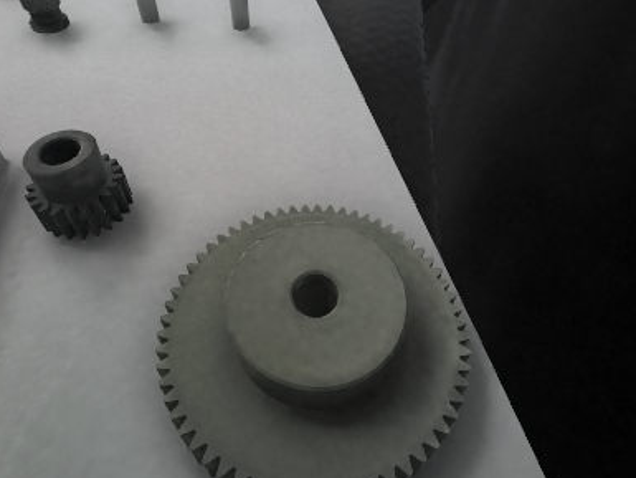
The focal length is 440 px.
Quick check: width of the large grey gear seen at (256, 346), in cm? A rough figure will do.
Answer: 6
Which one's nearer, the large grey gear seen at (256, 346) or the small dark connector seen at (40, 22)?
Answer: large grey gear
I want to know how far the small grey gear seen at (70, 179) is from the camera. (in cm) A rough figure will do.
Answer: 10
